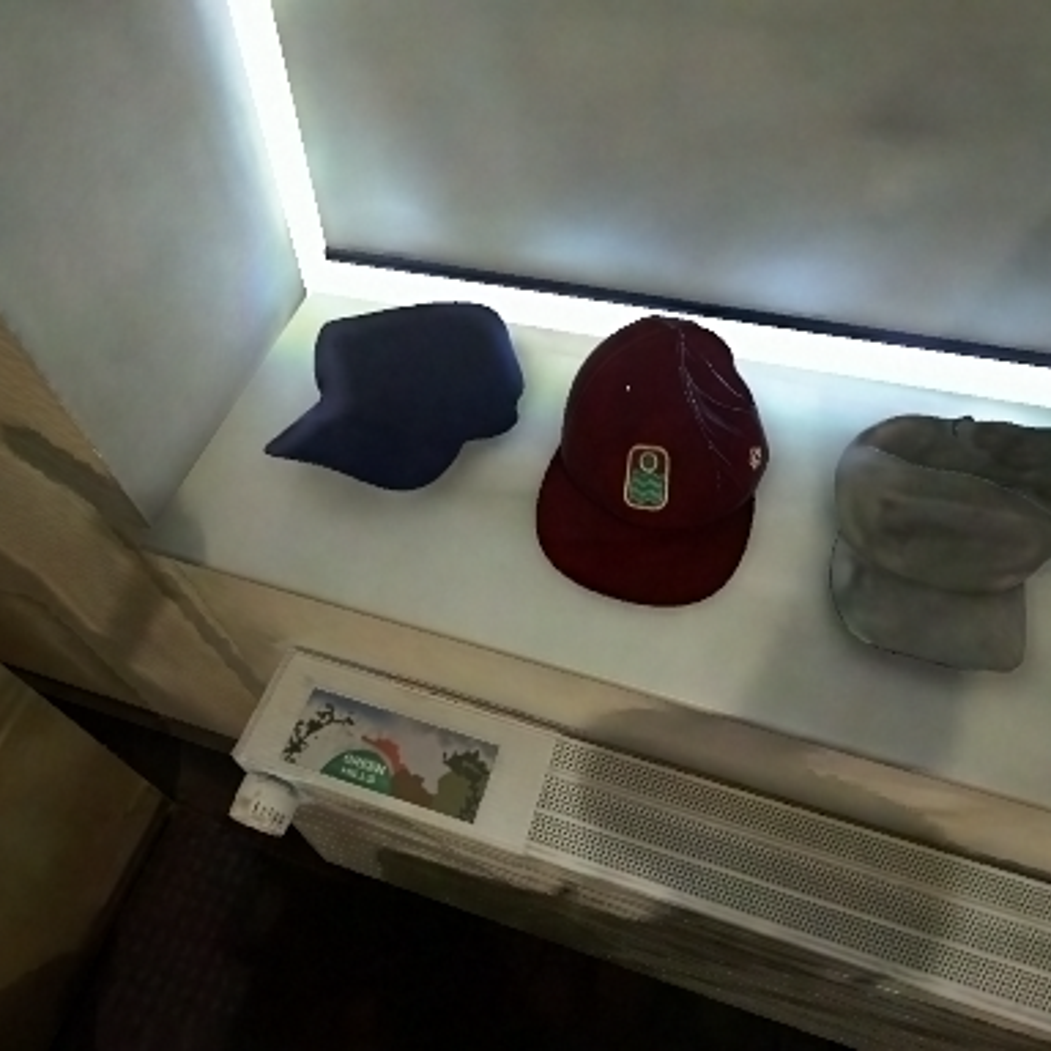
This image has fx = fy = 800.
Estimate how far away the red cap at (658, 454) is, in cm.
71.8
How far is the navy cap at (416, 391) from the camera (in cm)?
74.7
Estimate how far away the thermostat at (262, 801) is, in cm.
77.3
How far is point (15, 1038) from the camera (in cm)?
108.2
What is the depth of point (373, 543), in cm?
70.9
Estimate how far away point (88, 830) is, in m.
1.140
